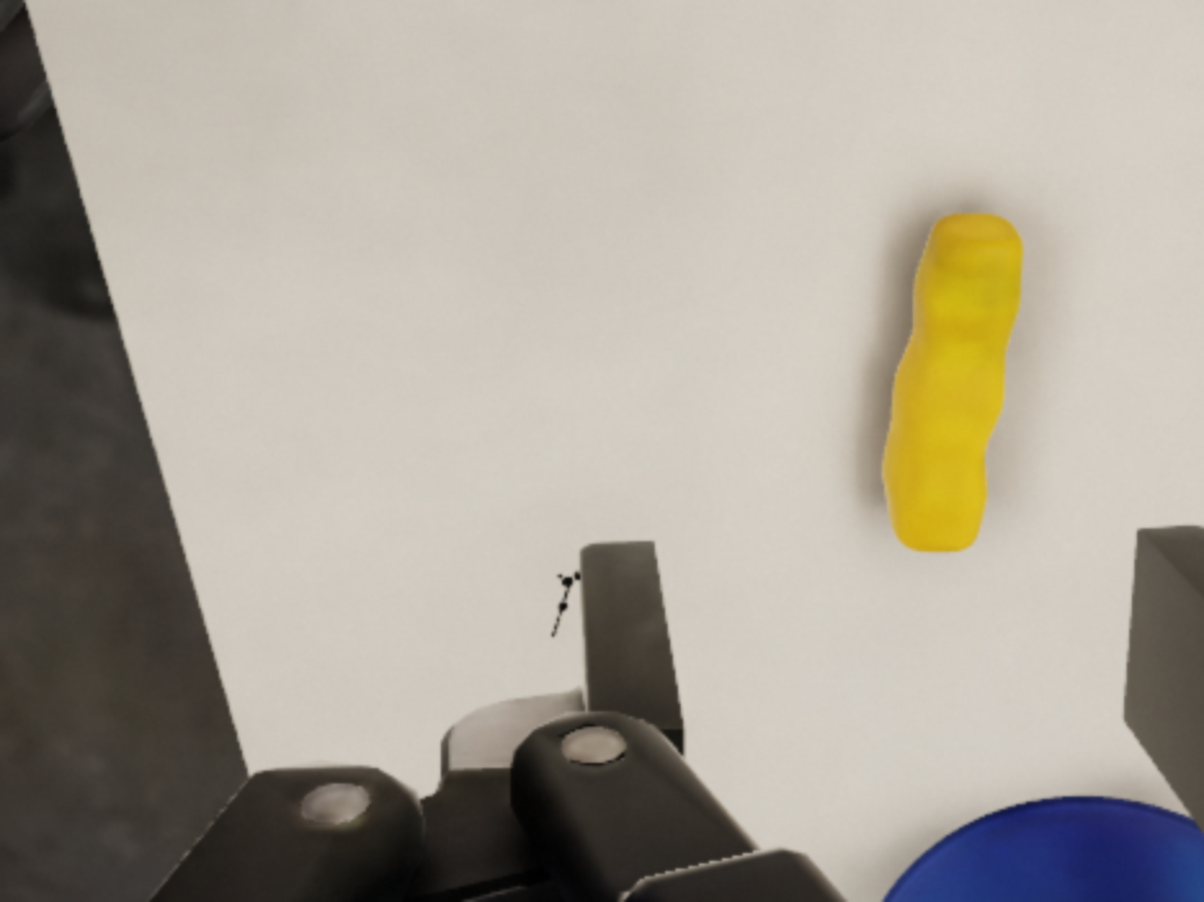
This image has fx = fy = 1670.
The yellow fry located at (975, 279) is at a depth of 22.3cm.
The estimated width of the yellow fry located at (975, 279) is 1.5cm.
